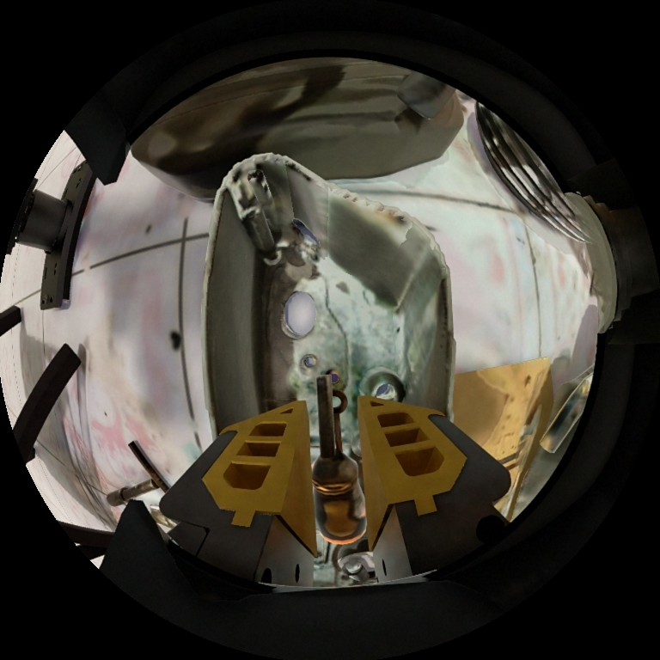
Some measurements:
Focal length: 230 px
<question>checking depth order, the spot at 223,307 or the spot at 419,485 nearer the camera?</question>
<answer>The spot at 419,485.</answer>
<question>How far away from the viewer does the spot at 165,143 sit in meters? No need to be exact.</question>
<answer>0.08m.</answer>
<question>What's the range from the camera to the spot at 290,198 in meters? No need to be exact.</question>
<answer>0.10m.</answer>
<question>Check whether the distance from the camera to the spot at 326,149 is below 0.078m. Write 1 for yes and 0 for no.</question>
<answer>0</answer>
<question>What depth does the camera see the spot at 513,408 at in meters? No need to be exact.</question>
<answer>0.14m.</answer>
